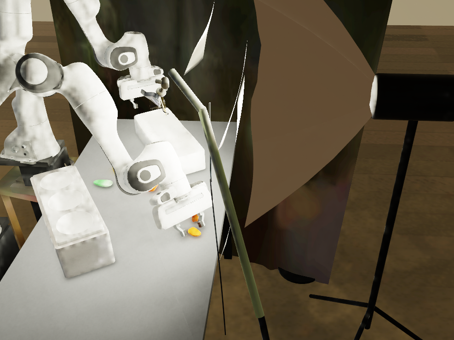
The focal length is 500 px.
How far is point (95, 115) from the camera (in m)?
1.386
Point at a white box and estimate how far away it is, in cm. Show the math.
Location: (83, 246)
Edge pixels: (46, 228), (97, 210)
Apparent size = sqrt((97 - 46)**2 + (228 - 210)**2) = 54 px
True size ~ 15.0 cm
Distance = focal length * true size / apparent size = 500 * 15.0 / 54 = 138.9 cm
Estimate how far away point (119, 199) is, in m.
1.712
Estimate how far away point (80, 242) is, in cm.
136.2
